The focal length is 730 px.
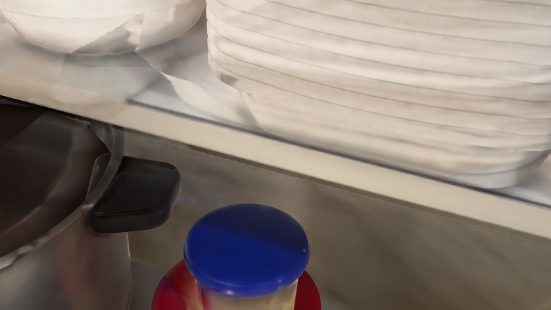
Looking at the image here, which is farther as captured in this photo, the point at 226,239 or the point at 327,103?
the point at 226,239

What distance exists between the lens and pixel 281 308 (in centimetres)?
60.9

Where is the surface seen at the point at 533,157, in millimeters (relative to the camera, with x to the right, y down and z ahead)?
(124, 1, 357)

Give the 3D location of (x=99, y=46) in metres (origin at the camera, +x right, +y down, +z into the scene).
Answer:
(-0.114, -0.070, 0.471)

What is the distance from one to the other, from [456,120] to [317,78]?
6.7 cm

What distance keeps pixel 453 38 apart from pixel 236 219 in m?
0.348

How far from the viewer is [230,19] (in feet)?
1.179

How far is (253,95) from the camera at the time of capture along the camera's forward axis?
0.390 m

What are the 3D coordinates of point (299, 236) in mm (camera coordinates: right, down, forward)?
(20, 68, 614)

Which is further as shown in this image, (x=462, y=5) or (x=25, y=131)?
(x=25, y=131)

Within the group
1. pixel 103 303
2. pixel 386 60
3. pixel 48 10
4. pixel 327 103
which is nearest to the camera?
pixel 386 60

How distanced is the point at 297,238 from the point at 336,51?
0.980ft

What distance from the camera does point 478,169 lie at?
363mm

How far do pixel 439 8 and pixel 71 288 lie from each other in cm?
41.9

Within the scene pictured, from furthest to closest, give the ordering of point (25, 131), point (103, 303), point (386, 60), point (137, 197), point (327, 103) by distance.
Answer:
1. point (25, 131)
2. point (103, 303)
3. point (137, 197)
4. point (327, 103)
5. point (386, 60)

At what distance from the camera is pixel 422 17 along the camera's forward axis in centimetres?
31.5

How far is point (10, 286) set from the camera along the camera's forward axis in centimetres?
55.3

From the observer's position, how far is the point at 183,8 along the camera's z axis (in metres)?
0.471

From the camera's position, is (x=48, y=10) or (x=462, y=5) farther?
(x=48, y=10)

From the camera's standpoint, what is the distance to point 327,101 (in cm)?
35.7

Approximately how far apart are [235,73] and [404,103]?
0.292ft

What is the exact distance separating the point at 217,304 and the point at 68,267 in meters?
0.125

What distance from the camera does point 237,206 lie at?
64.3 cm
